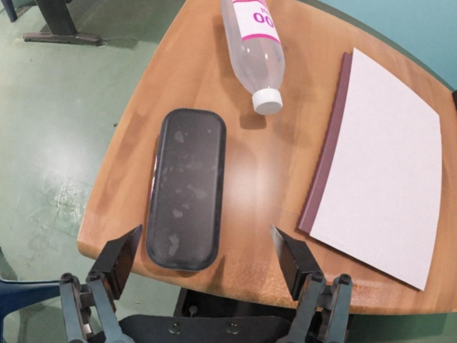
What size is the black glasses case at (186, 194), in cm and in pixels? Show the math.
True size ≈ 14.5 cm
Edge pixels: (179, 270), (195, 108)
Size in pixels = √((195 − 179)² + (270 − 108)²) = 163 px
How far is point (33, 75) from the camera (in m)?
1.05
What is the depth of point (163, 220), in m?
0.20
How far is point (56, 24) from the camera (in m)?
0.97
